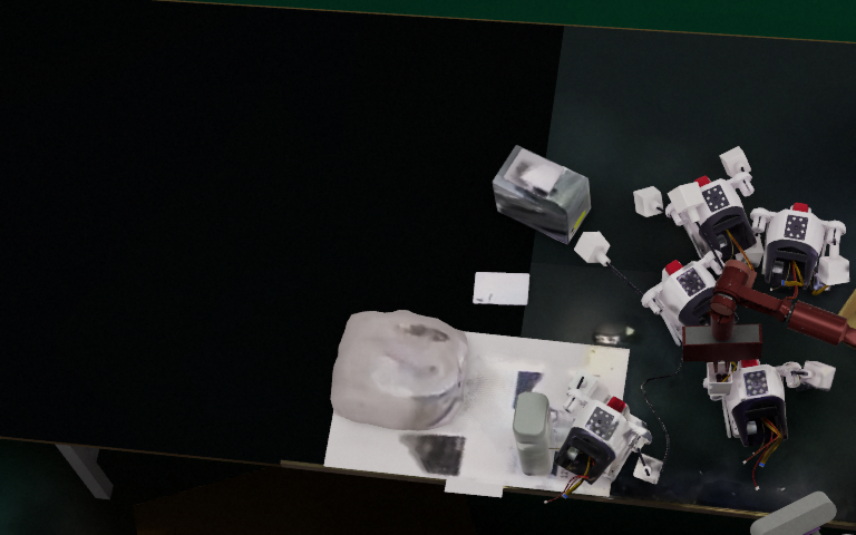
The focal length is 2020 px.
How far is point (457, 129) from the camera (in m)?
4.88
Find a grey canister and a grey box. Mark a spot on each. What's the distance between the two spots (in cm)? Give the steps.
Grey canister: at (532, 435), depth ~ 423.9 cm
Grey box: at (550, 206), depth ~ 459.0 cm
Offset across the image ~ 49.4 cm
Depth offset = 459.0 - 423.9 = 35.1 cm
Distance = sqrt(offset across the image**2 + depth offset**2) = sqrt(49.4**2 + 35.1**2) = 60.6 cm
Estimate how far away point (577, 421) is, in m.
4.34
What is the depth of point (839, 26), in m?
5.77
